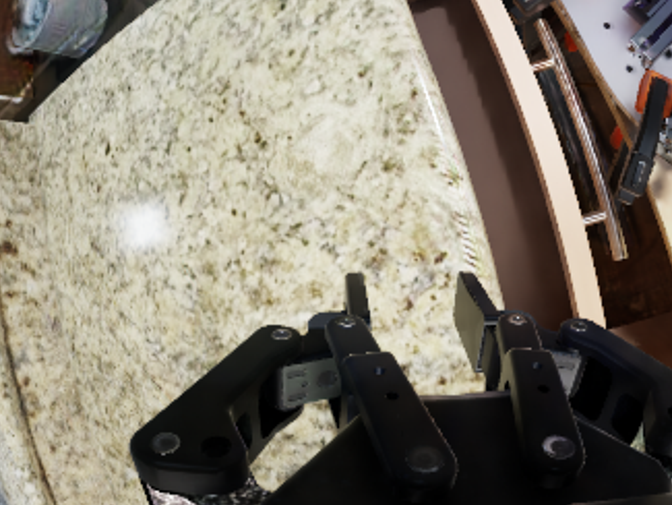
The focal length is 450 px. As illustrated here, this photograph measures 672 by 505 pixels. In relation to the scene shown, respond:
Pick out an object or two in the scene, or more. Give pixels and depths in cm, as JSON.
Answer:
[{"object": "gray bin", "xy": [56, 9], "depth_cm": 141.0}]

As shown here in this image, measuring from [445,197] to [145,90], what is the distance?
0.985 ft

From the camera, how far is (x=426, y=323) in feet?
0.94

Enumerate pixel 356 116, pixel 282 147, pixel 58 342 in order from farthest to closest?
pixel 58 342 → pixel 282 147 → pixel 356 116

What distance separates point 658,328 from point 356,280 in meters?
0.87

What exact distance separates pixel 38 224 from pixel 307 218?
0.38m

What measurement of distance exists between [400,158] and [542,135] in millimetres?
104

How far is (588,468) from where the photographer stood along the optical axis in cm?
7.1

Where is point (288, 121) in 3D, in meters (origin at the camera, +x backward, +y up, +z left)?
(-0.321, 0.097, 0.035)

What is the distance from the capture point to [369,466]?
0.08m

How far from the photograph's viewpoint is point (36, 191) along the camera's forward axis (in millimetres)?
474

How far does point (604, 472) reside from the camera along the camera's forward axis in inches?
2.72

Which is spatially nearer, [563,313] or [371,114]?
[371,114]

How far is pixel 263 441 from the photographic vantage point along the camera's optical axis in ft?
0.36

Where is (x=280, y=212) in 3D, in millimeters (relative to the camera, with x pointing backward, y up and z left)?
(-329, 30, 41)

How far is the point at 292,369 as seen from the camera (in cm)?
11.6

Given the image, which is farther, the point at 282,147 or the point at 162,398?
the point at 162,398

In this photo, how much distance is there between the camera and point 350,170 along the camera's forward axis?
11.94 inches
